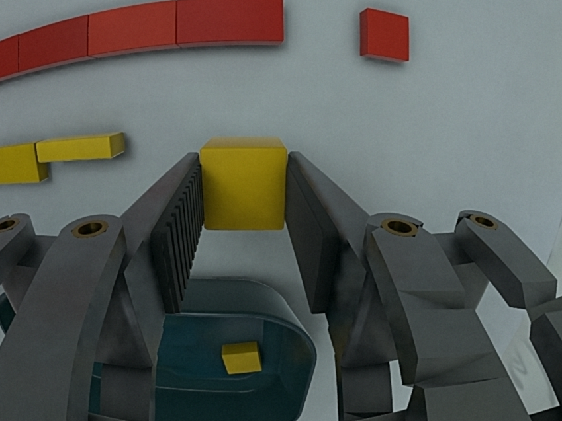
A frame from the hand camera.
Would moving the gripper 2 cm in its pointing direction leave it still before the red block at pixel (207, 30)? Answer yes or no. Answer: yes
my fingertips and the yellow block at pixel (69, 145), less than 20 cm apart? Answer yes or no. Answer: yes
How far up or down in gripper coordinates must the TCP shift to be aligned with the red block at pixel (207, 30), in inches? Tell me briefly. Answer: You'd move 2.7 in up.
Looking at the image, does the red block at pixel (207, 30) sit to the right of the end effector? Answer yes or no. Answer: no
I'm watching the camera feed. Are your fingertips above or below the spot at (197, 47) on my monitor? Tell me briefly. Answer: The fingertips appear below the spot at (197, 47) in the photo.
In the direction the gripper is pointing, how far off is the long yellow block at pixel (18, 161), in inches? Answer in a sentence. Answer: Only counting the approach direction, the long yellow block at pixel (18, 161) is forward of the fingertip plane by 2.1 in.
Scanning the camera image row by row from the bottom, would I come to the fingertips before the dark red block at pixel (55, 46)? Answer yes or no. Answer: Yes.
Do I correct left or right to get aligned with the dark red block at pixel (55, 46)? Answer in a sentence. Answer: In this image, the dark red block at pixel (55, 46) sits on the gripper's left.
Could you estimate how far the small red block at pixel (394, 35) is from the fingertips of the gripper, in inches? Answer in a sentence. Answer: The gap between the jaw tips and the small red block at pixel (394, 35) is about 5.1 in.
